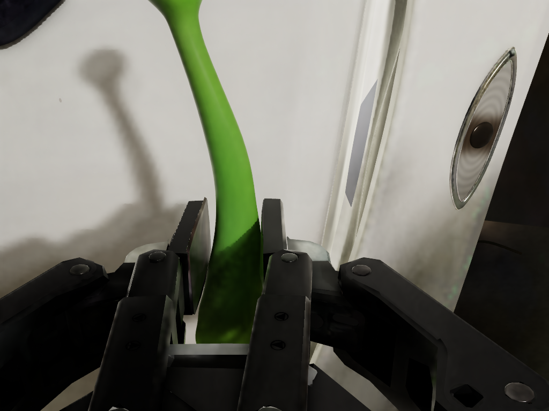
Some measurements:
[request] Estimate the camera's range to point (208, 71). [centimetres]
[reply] 15.1
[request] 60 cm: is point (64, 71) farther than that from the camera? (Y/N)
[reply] N
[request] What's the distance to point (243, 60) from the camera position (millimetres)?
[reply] 252
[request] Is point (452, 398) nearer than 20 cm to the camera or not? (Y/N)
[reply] Y
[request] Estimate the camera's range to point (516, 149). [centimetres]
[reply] 122.8
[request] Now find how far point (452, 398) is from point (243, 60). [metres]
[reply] 0.193
